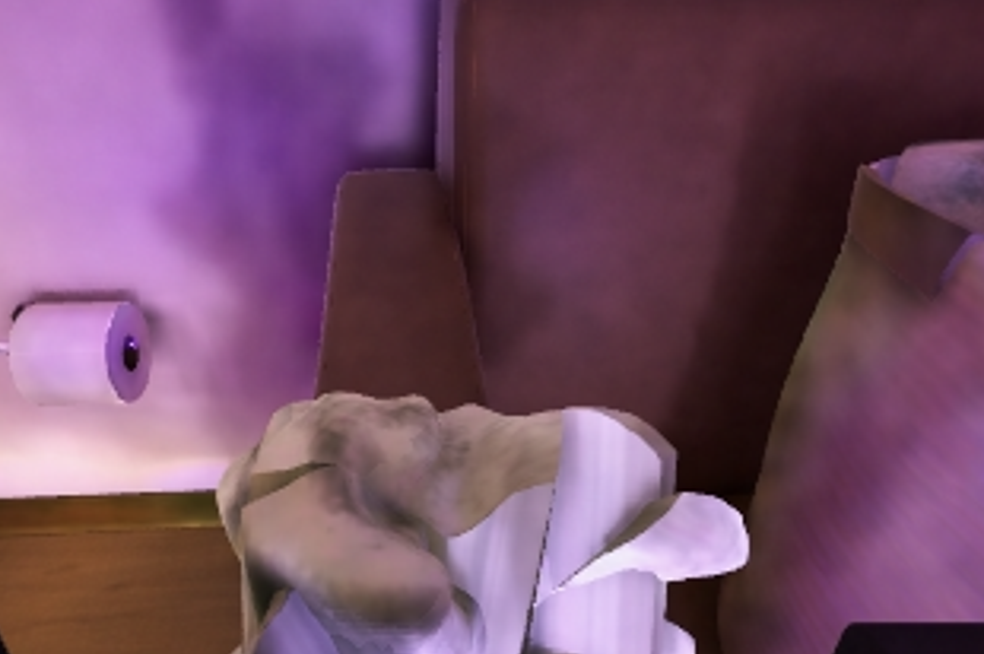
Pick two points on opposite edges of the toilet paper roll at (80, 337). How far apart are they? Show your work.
True span: about 11.2 cm
Opposite edges: (80, 301), (80, 402)
Apparent span = 402 - 301 = 101 px
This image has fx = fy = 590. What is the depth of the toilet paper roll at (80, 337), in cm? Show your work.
Depth = focal length * true span / apparent span = 590 * 11.2 / 101 = 65.4 cm
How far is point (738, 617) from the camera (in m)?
0.406
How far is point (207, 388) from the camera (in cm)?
82.4
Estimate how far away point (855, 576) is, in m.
0.306
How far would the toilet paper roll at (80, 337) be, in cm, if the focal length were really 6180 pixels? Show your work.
Depth = focal length * true span / apparent span = 6180 * 11.2 / 101 = 685.3 cm
